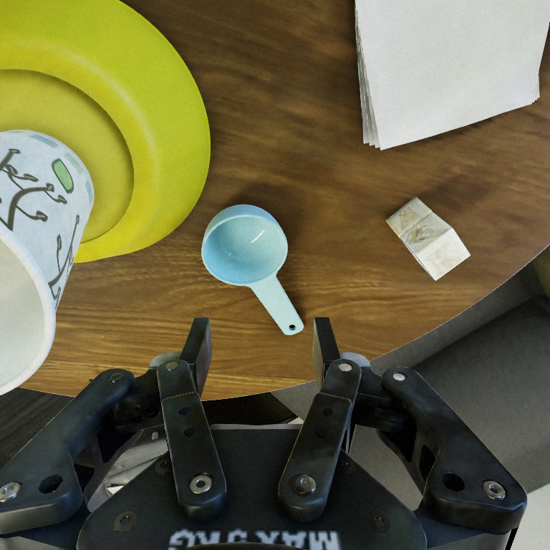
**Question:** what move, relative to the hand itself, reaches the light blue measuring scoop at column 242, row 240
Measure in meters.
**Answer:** 0.020 left; 0.004 up; 0.131 forward

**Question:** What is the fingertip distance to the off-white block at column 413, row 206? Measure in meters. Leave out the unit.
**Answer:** 0.180

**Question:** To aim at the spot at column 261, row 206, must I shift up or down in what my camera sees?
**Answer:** up

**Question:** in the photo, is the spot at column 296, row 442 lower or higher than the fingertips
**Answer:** lower

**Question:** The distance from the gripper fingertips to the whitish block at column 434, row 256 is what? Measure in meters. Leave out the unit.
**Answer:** 0.147

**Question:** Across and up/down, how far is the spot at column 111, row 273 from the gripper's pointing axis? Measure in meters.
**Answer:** 0.123 left; 0.020 down

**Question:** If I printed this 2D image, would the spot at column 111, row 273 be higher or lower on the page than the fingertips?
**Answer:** higher

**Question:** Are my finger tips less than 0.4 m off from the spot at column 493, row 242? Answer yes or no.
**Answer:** yes

